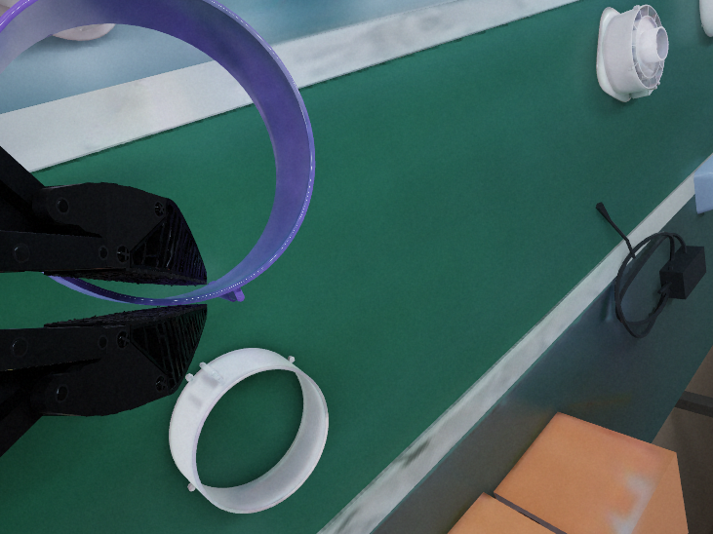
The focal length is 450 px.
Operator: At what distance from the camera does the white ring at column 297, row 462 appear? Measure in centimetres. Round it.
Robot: Maybe 41 cm.
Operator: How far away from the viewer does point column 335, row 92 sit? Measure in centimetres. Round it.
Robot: Depth: 43 cm.
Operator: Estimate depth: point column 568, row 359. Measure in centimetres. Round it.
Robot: Its depth is about 72 cm.
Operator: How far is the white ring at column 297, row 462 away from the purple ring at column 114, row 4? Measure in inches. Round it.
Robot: Looks like 14 in.
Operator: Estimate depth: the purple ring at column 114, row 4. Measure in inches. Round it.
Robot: Estimated at 7 in.
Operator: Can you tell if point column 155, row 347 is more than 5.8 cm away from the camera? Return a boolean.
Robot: True
